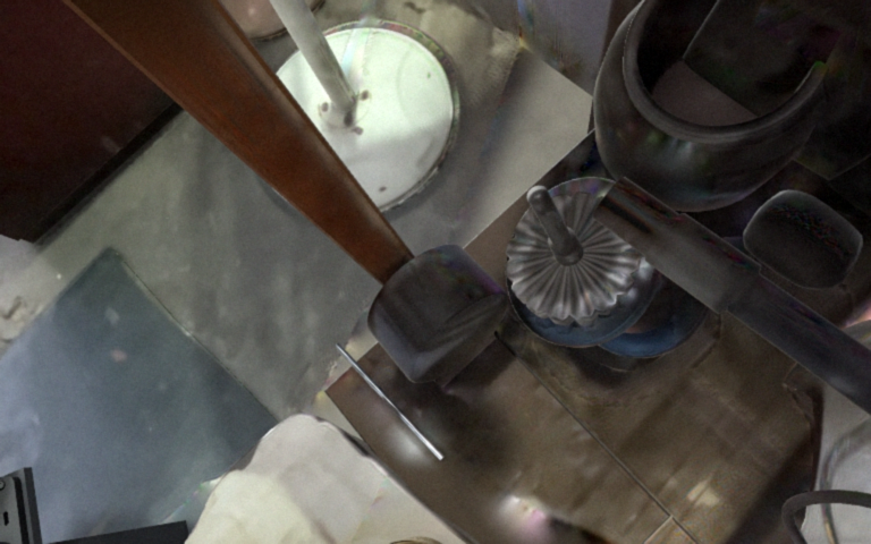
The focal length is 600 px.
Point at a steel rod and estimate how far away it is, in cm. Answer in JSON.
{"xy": [411, 425], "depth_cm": 69.0}
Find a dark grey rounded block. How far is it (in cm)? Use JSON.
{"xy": [433, 307], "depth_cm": 56.2}
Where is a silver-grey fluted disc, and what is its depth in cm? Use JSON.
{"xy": [576, 253], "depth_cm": 51.5}
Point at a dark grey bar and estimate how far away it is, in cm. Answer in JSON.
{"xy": [721, 269], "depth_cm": 35.5}
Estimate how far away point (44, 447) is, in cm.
106.2
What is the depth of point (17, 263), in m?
1.186
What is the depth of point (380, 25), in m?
1.171
